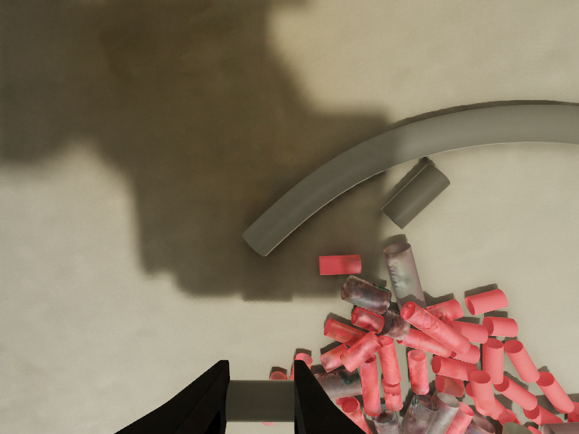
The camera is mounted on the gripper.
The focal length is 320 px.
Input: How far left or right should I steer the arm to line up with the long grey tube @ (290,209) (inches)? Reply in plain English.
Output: 0.4 inches right to line up with the long grey tube @ (290,209).
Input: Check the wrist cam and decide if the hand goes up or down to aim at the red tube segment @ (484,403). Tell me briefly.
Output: I'd say down.
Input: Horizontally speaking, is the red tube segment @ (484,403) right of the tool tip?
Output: yes
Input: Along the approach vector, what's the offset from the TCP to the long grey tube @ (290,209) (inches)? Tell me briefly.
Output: It's 1.4 inches.
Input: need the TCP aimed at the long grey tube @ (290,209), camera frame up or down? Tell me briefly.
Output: Nudge it up.
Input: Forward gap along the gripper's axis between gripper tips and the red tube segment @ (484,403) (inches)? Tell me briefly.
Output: 1.0 inches forward.
